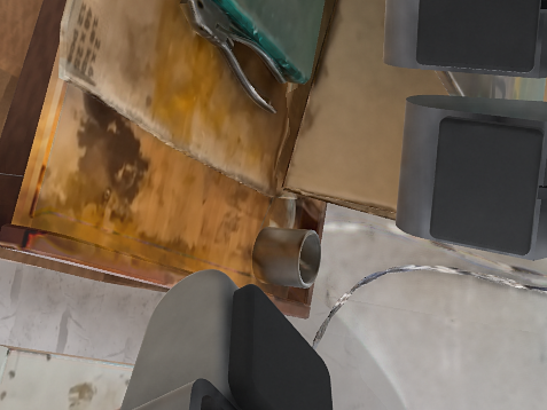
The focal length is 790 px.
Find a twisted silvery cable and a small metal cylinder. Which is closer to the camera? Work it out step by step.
Twisted silvery cable: at (462, 271), depth ≈ 101.2 cm
Small metal cylinder: at (290, 259), depth ≈ 86.0 cm
Comparison: 86.0 < 101.2
Answer: small metal cylinder
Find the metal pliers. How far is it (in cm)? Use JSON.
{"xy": [192, 5], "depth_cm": 71.6}
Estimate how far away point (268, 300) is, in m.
0.12
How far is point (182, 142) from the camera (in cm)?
74.0
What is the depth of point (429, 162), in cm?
13.2
